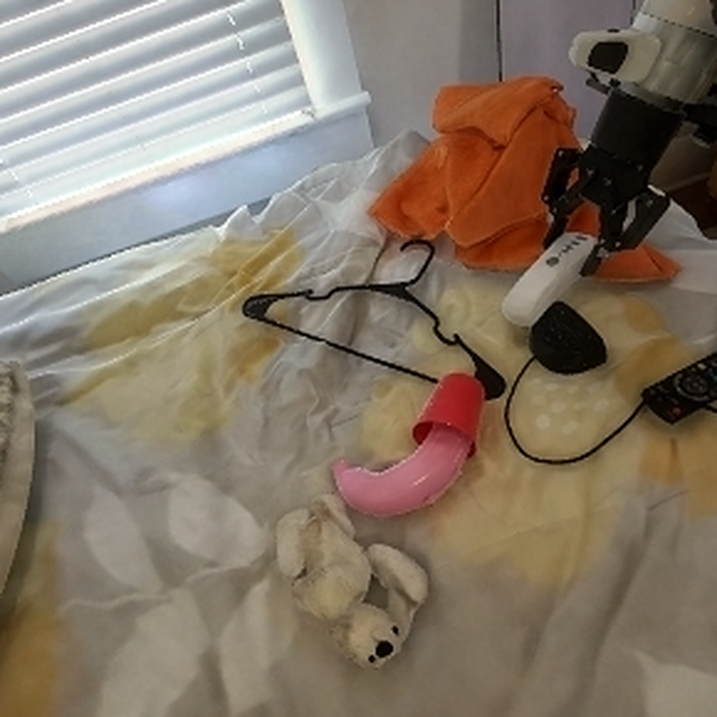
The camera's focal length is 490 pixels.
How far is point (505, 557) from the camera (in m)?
0.495
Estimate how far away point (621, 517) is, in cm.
48.3
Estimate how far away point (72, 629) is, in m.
0.559
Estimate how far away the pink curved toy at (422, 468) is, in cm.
55.6
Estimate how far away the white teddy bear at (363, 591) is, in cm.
50.1
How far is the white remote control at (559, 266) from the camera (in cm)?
58.7
